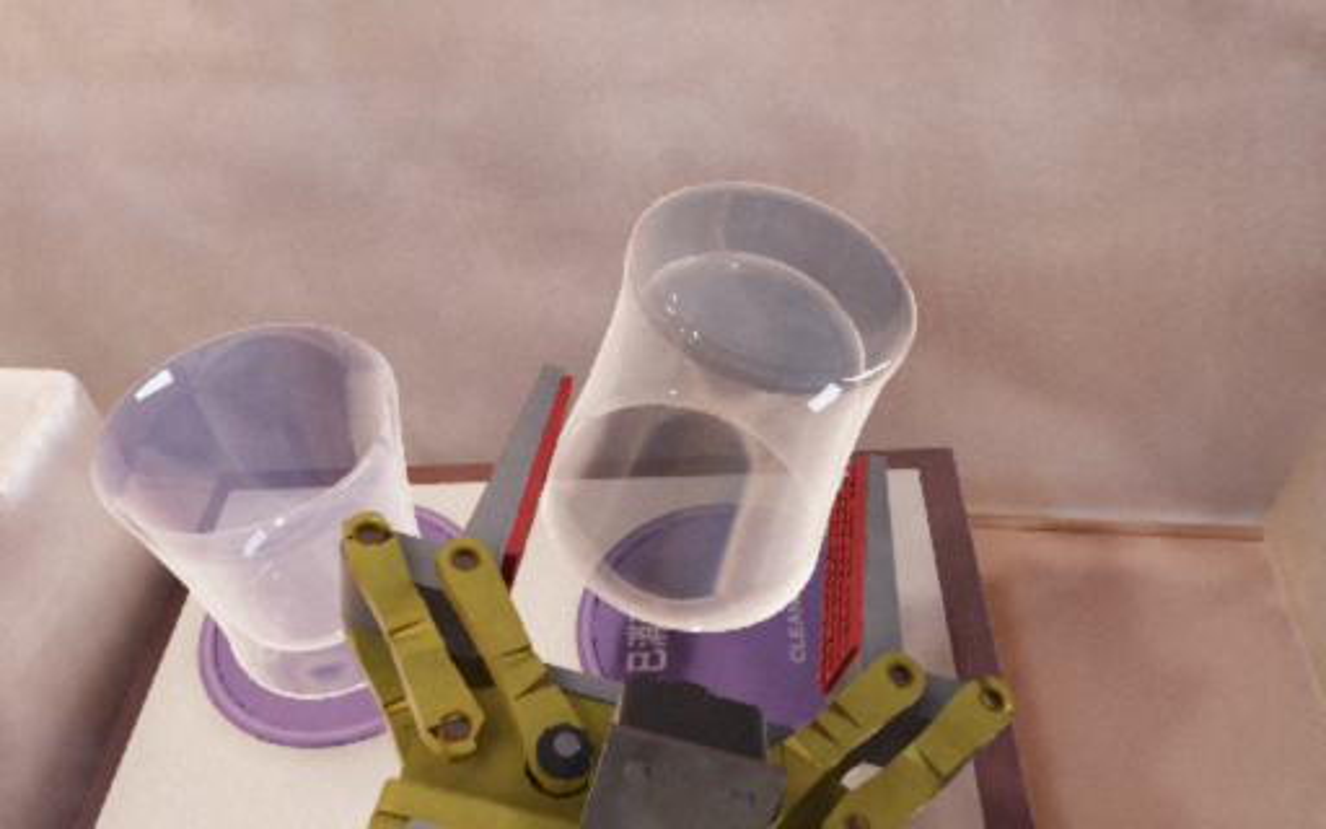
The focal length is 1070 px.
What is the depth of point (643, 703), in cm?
16.6
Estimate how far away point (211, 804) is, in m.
0.291
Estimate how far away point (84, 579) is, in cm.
31.8
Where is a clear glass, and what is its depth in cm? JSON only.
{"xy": [723, 423], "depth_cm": 21.5}
